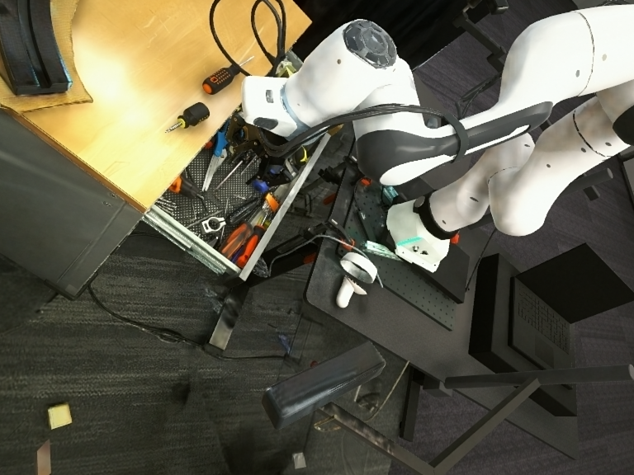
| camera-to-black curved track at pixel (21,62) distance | 22.5 inches |
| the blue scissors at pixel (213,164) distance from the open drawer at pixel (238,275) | 10.2 inches |
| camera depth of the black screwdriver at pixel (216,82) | 32.2 inches |
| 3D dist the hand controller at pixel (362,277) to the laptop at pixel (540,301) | 29.2 inches |
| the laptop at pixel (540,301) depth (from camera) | 56.1 inches |
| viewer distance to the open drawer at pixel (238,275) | 32.7 inches |
